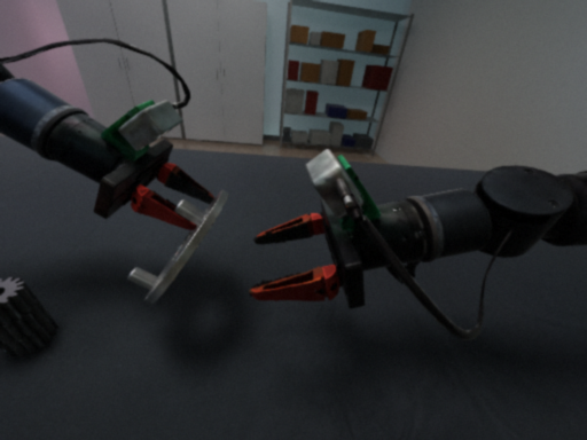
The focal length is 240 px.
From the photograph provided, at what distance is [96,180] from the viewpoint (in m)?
0.248

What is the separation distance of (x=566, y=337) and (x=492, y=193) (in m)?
0.325

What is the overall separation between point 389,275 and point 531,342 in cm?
19.7

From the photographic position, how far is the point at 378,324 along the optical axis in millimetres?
328

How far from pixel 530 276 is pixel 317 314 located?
427 millimetres

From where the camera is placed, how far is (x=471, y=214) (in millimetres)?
197

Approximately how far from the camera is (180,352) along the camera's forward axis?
272 millimetres

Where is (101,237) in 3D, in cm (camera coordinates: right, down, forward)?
(-33.5, 3.1, 41.7)

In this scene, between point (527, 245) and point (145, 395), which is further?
point (145, 395)

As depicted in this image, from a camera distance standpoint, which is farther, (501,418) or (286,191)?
(286,191)

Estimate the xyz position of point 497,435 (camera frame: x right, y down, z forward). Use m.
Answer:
(0.201, 0.213, 0.236)

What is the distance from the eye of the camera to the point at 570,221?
0.635 feet

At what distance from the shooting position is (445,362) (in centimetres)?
29.3

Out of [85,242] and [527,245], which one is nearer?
[527,245]

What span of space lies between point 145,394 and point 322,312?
217 millimetres

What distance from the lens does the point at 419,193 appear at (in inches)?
28.56

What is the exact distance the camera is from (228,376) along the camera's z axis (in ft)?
0.841
